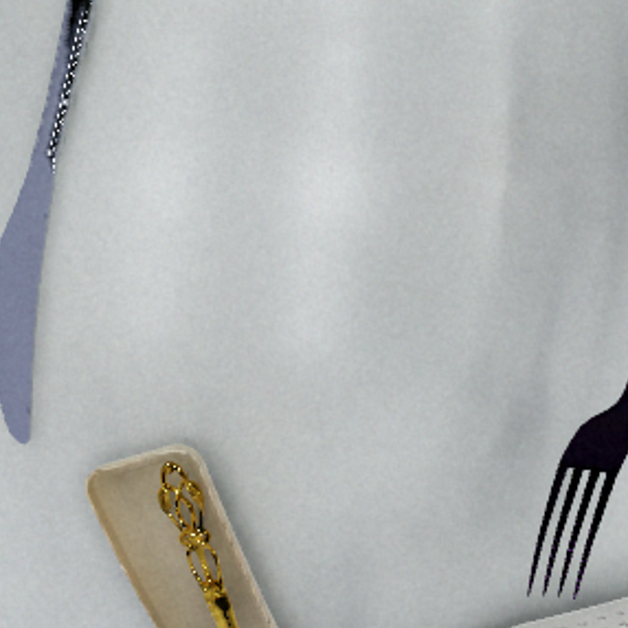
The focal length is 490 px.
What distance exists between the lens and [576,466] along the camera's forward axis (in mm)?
135

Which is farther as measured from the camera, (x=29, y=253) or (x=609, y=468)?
(x=29, y=253)

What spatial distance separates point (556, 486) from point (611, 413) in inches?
1.15

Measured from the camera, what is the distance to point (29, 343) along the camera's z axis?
17.7 cm

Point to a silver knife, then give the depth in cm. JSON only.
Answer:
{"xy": [27, 262], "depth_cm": 17.5}

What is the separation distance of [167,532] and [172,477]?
26mm

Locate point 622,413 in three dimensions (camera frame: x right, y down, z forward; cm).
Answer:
(9.2, 2.8, 12.4)

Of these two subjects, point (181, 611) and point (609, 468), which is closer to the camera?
point (609, 468)

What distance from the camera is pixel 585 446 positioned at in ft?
0.436

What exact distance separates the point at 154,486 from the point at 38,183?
0.435 feet

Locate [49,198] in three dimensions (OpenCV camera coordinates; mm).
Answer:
(-105, -47, 173)

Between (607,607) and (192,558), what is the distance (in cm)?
20.5

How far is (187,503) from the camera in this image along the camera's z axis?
17.8cm

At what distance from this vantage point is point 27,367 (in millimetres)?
178

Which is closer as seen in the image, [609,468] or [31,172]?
[609,468]

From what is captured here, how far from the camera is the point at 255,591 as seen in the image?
0.565 feet

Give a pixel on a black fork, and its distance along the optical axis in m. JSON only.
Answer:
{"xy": [611, 431], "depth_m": 0.129}

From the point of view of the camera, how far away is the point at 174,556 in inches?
7.32

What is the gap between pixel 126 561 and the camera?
174mm
